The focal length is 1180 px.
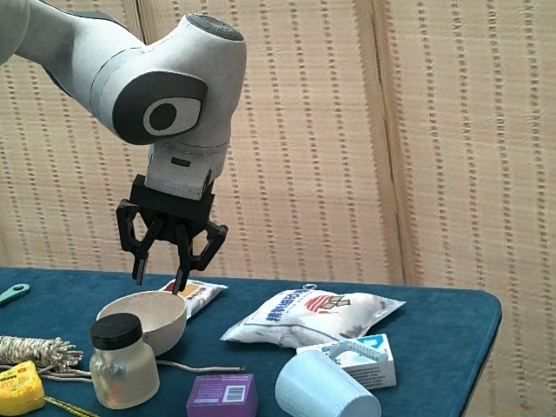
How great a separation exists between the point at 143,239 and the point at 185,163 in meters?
0.145

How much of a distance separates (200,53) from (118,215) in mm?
249

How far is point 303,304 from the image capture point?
1.545 metres

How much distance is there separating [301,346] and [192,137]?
0.343 meters

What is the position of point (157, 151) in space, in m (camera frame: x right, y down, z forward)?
(-0.133, -0.063, 1.304)

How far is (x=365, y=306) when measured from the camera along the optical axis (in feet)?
5.068

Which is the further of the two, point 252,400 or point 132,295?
point 132,295

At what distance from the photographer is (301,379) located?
1.317 metres

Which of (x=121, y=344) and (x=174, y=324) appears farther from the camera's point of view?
(x=174, y=324)

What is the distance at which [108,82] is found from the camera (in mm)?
1221

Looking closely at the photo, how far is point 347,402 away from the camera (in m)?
1.270

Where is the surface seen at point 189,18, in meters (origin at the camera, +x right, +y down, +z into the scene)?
(-0.095, -0.205, 1.268)

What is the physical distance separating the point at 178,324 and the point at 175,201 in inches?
10.93

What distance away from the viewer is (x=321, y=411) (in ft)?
4.218

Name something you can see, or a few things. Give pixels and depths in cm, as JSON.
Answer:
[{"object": "jar", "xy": [135, 373], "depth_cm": 143.3}, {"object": "green utensil", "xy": [13, 294], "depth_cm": 177.6}, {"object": "coiled rope", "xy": [8, 352], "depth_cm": 157.5}, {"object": "light blue cup", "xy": [300, 388], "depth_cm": 131.3}, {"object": "yellow tape measure", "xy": [23, 388], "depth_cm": 146.0}, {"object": "white flour bag", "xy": [327, 321], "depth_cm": 149.6}]

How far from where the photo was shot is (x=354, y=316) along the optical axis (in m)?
1.519

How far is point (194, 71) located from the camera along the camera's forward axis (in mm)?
1248
